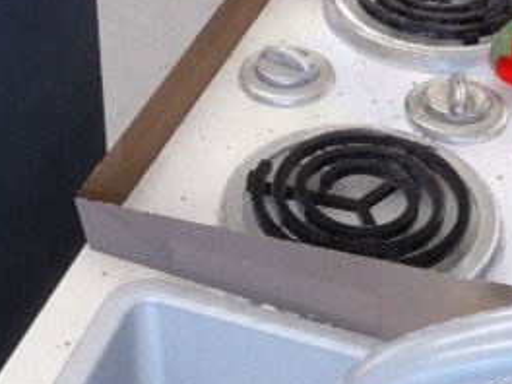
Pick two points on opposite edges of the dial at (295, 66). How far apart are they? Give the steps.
Actual size ≈ 3.4 cm
Endpoints: (256, 66), (318, 66)
Apparent size = 318 - 256 = 62 px
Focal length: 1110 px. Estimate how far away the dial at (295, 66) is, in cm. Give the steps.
Distance from the camera = focal length · actual size / apparent size = 1110 · 3.4 / 62 = 60.9 cm
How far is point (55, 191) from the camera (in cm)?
85.9
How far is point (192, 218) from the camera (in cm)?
54.5
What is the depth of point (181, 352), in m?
0.505
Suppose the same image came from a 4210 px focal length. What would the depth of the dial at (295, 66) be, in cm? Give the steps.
Distance from the camera = focal length · actual size / apparent size = 4210 · 3.4 / 62 = 230.9 cm
